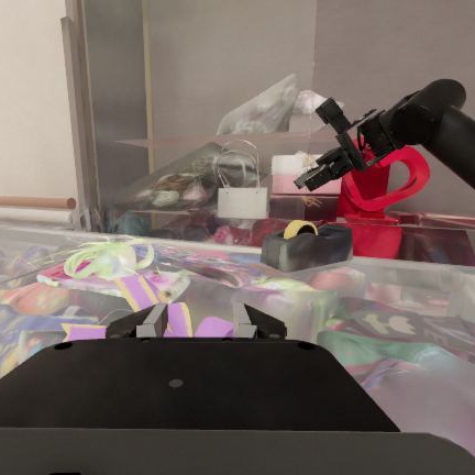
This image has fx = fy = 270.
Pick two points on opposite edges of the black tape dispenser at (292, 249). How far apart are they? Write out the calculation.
True span ≈ 15.0 cm
Endpoints: (260, 254), (352, 242)
Span in pixels = √((352 - 260)² + (254 - 242)²) = 93 px
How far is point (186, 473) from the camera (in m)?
0.014
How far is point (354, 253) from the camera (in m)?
1.009
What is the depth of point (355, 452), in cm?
1.5
